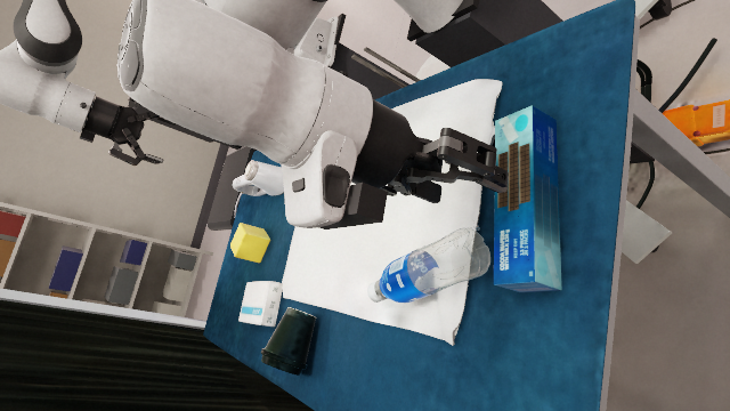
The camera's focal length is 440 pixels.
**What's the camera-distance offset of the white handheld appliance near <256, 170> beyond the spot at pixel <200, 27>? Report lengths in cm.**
about 83.0 cm

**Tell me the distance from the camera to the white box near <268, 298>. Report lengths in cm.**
about 98.0 cm

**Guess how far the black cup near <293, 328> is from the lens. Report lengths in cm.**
about 80.5 cm

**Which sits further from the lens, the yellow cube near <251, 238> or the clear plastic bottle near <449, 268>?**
the yellow cube

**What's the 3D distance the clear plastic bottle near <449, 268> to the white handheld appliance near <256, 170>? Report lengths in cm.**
about 70.9 cm

